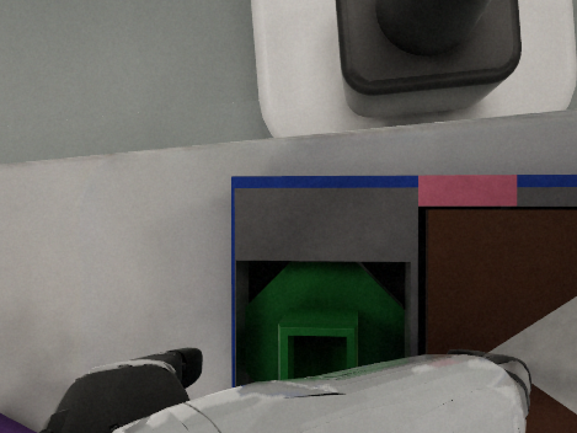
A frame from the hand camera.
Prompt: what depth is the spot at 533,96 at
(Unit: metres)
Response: It's about 0.724 metres away.

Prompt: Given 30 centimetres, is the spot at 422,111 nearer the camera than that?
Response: No

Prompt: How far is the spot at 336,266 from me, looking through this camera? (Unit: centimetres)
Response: 21.3 centimetres from the camera.

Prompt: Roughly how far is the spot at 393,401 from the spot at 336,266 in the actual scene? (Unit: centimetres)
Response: 13.0 centimetres or so.

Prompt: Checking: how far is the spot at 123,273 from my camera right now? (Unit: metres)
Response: Approximately 0.263 metres.

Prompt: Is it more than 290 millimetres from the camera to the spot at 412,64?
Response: Yes

